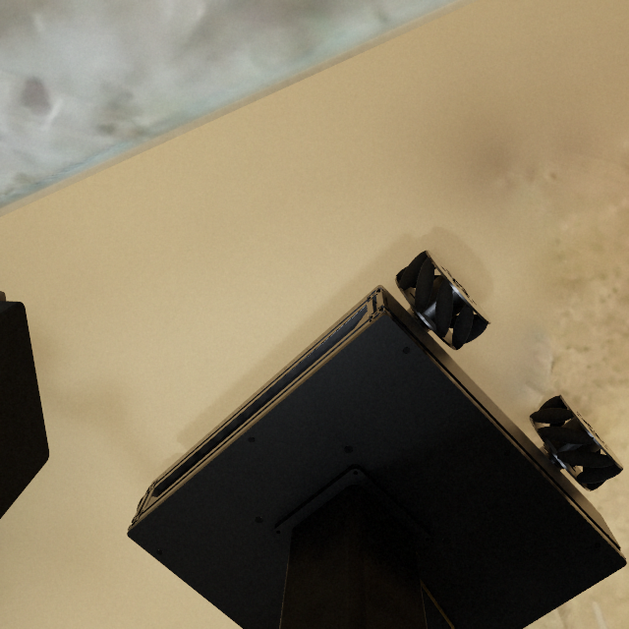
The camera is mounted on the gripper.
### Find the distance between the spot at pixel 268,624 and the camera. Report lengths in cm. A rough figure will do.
101 cm

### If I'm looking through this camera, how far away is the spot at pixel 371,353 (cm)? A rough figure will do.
83 cm

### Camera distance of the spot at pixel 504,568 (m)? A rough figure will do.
0.94 m

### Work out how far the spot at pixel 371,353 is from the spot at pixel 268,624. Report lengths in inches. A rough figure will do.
20 in

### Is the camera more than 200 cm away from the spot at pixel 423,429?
No

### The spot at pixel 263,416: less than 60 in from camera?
Yes

